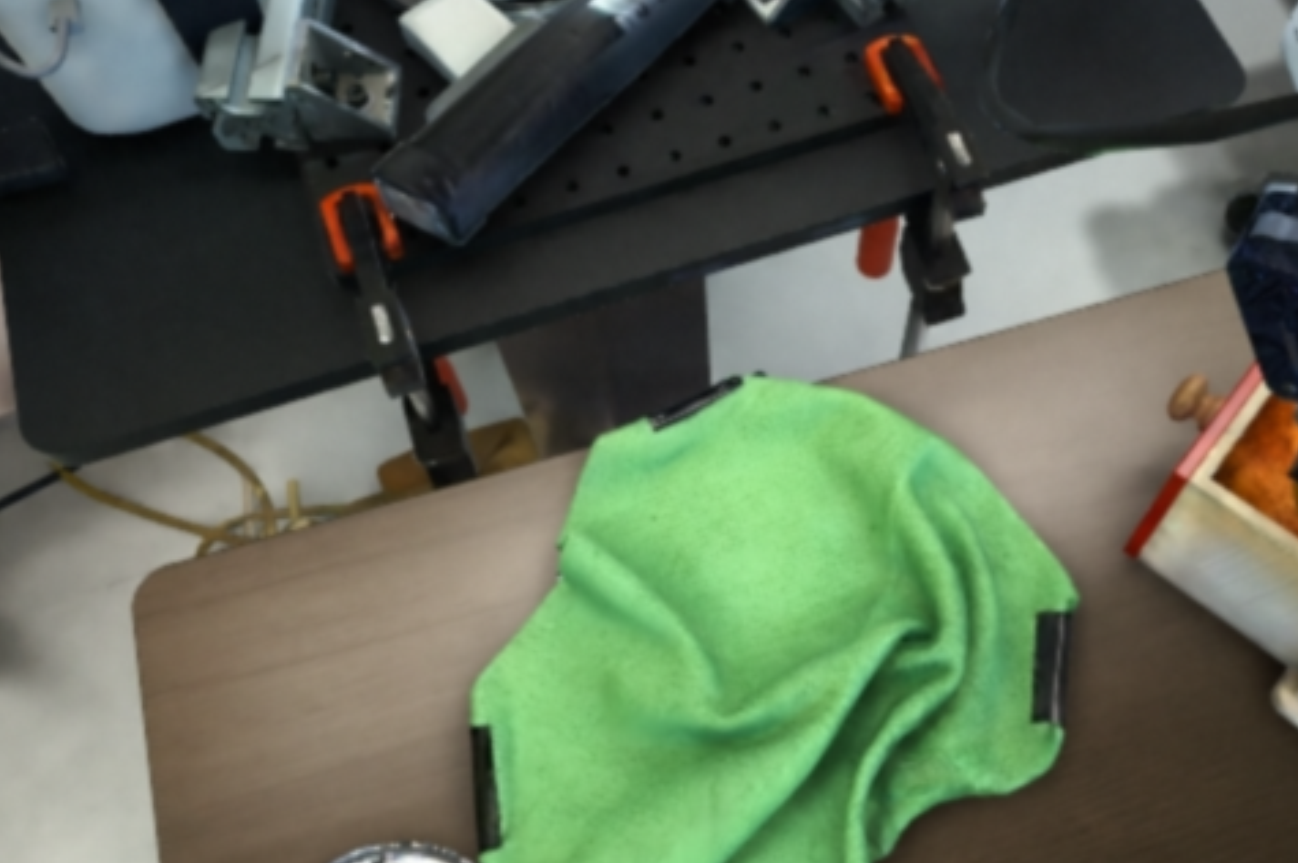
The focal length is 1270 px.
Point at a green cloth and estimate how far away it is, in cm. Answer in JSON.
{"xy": [741, 796], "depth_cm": 49.3}
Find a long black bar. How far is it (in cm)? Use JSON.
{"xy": [594, 34], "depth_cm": 56.7}
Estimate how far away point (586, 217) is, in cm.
59.5
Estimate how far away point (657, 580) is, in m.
0.556
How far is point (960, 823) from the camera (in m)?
0.520
